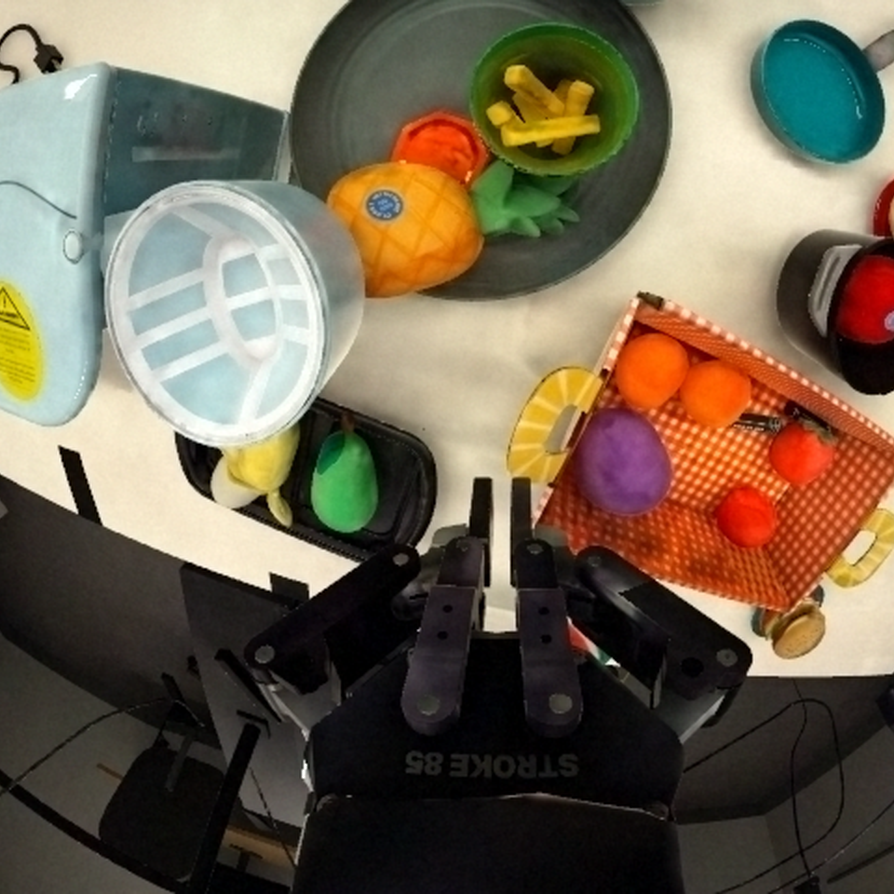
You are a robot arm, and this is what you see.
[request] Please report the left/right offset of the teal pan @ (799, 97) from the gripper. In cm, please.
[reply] right 21.9 cm
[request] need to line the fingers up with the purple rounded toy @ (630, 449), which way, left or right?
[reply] right
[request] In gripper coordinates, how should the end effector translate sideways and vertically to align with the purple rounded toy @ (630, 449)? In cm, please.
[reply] right 8.4 cm; down 4.9 cm
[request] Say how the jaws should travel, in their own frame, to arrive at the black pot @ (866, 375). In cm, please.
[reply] right 27.7 cm; up 1.3 cm; forward 14.0 cm
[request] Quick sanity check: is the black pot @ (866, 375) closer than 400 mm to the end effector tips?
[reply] yes
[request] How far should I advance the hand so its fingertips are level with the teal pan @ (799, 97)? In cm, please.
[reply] around 19.1 cm
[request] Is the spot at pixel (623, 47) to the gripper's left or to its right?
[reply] right
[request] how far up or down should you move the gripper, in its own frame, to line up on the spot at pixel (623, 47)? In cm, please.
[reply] up 22.8 cm
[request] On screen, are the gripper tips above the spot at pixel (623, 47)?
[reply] no
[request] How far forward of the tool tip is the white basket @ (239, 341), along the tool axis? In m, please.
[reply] around 0.054 m
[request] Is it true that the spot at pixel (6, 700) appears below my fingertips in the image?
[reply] yes
